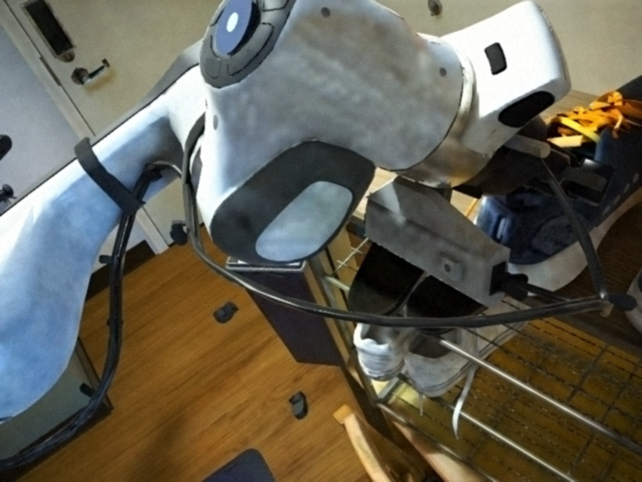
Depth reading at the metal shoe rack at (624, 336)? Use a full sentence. The scene depth at the metal shoe rack at (624, 336) is 58.1 cm.
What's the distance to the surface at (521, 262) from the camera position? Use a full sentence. From the viewpoint of this photo, the surface at (521, 262) is 56.4 cm away.
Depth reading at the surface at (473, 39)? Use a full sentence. The photo places the surface at (473, 39) at a depth of 40.9 cm.
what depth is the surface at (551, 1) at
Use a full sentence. Along the camera's viewing axis, the surface at (551, 1) is 156.6 cm out.
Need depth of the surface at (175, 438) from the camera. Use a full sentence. In camera coordinates, the surface at (175, 438) has a depth of 227.6 cm.
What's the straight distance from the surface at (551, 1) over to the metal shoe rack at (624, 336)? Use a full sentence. The vector from the surface at (551, 1) to the metal shoe rack at (624, 336) has a length of 120.9 cm.
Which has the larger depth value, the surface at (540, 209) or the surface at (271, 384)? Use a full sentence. Looking at the surface at (540, 209) and the surface at (271, 384), the one further back is the surface at (271, 384).
